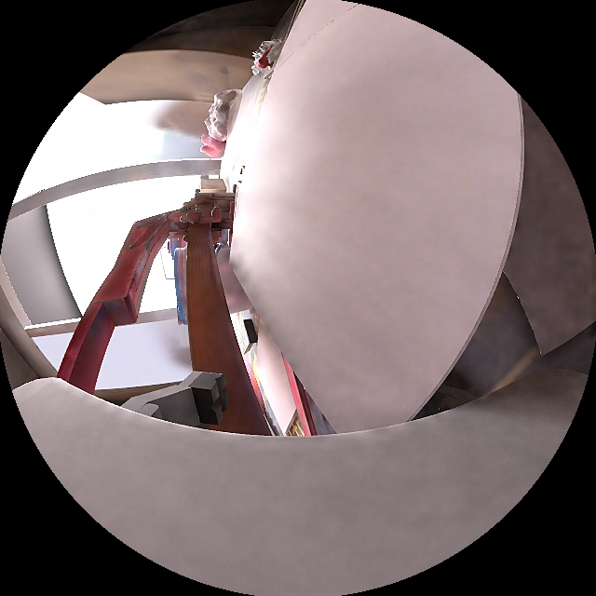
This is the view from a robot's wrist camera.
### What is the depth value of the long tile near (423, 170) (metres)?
0.040 meters

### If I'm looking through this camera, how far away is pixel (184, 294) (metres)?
0.429 meters

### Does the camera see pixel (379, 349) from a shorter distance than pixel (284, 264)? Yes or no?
yes

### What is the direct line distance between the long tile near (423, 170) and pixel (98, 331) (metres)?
0.245 meters

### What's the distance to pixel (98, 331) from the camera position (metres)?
0.128 meters

